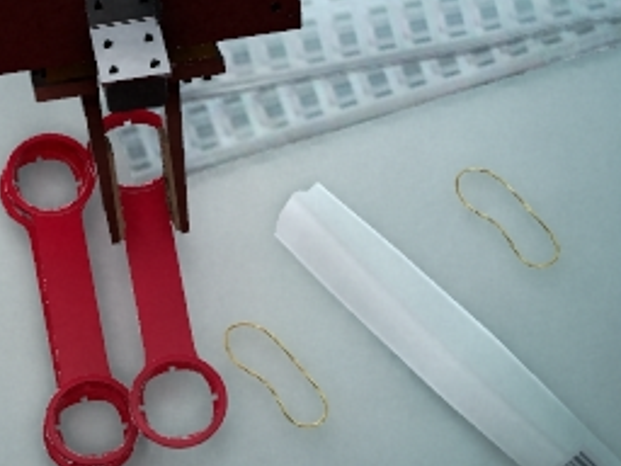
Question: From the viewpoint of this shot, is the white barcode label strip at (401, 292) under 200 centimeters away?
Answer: Yep

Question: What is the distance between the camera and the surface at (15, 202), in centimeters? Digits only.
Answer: 95.7

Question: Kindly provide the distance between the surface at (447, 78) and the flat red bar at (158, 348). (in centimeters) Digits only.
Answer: 19.0

